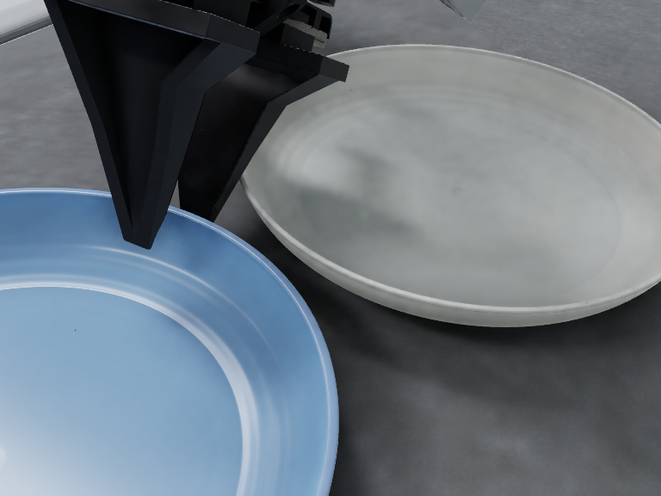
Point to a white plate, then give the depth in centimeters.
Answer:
(507, 235), 29.7 centimeters

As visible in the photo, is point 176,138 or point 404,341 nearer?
point 176,138

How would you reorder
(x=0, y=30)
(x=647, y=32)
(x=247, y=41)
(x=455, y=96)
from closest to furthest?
(x=247, y=41), (x=455, y=96), (x=0, y=30), (x=647, y=32)

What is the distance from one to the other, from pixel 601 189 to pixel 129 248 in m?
0.208

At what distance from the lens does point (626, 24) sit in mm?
494

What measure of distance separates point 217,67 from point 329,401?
0.329 feet

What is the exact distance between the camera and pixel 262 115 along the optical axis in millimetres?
267

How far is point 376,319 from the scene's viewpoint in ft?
0.865

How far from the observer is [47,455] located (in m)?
0.210

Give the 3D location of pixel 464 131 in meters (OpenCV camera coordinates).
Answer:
(0.067, -0.059, 0.360)

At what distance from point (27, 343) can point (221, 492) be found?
0.284 feet

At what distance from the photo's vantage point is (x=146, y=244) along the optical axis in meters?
0.242

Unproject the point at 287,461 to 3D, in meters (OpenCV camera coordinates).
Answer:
(-0.012, 0.060, 0.205)

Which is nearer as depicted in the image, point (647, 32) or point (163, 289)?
point (163, 289)

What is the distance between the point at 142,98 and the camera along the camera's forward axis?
0.230 m

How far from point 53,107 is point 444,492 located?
0.270 m

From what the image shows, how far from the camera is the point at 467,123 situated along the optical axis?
36.6 cm

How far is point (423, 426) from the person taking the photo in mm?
229
